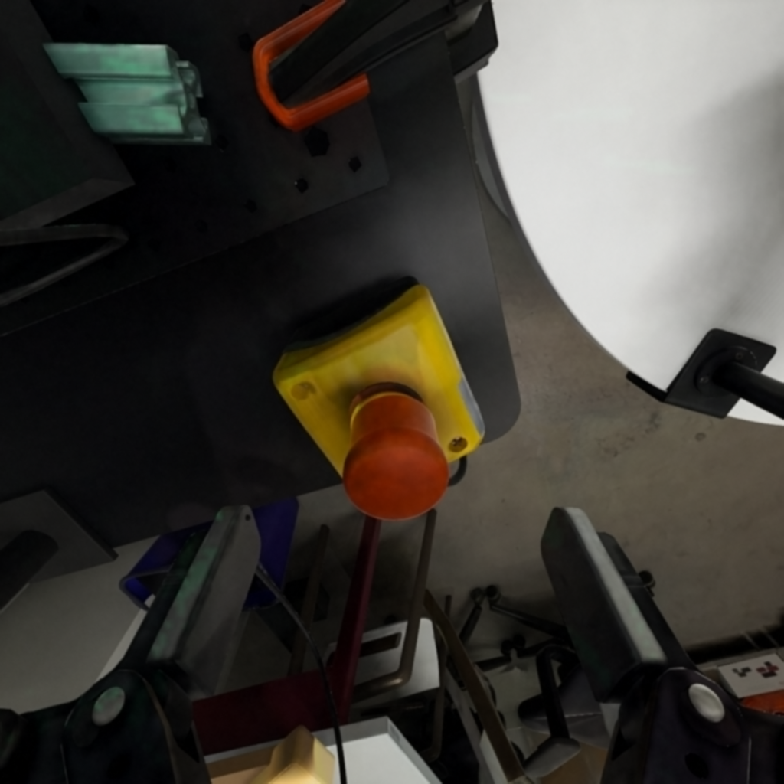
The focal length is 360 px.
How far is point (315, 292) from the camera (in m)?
0.19
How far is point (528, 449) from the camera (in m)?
1.26
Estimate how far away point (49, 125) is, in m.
0.12
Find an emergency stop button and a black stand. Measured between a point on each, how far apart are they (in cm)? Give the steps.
Emergency stop button: pixel (406, 470), depth ≈ 11.7 cm
Black stand: pixel (711, 367), depth ≈ 36.1 cm
Gap across the image ≈ 32.0 cm
Depth gap = 36.1 - 11.7 = 24.4 cm
Total distance = √(gap across the image² + depth gap²) = √(32.0² + 24.4²) = 40.2 cm
